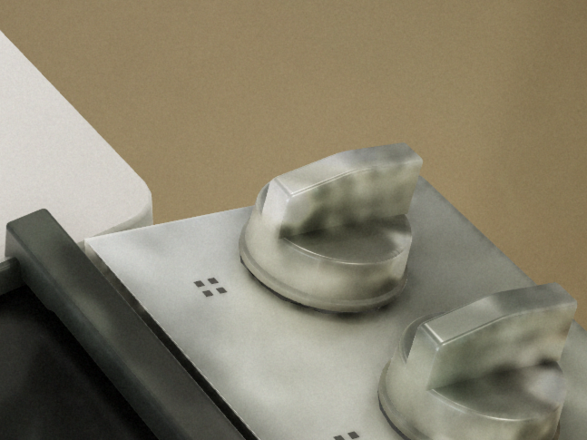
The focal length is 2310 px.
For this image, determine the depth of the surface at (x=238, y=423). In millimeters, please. About 655 millimeters
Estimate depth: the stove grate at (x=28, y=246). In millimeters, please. About 680 millimeters
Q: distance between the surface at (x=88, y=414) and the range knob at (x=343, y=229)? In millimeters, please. About 101 millimeters
